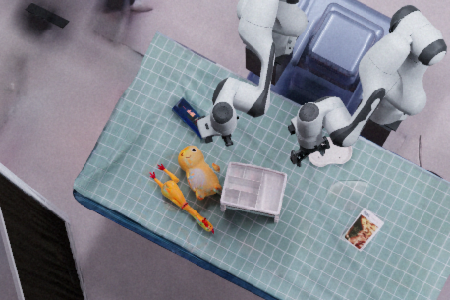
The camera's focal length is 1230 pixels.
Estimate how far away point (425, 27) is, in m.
3.992
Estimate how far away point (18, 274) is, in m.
3.681
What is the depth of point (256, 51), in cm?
402.7
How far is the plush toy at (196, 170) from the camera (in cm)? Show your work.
Actual span ≈ 20.0 cm
Edges: (183, 148), (211, 194)
Span in the image = √((211 - 183)² + (194 - 148)²) = 54 px
Distance = focal length × actual span / span in the image = 1230 × 20.0 / 54 = 455.6 cm
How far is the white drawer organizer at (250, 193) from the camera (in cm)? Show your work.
Actual span ≈ 22.1 cm
Edges: (224, 185), (282, 197)
Span in the image = √((282 - 224)² + (197 - 185)²) = 59 px
Distance = focal length × actual span / span in the image = 1230 × 22.1 / 59 = 460.7 cm
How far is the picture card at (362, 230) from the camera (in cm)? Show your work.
Actual span ≈ 14.1 cm
Edges: (351, 245), (374, 215)
Span in the image = √((374 - 351)² + (245 - 215)²) = 38 px
Distance = focal length × actual span / span in the image = 1230 × 14.1 / 38 = 456.4 cm
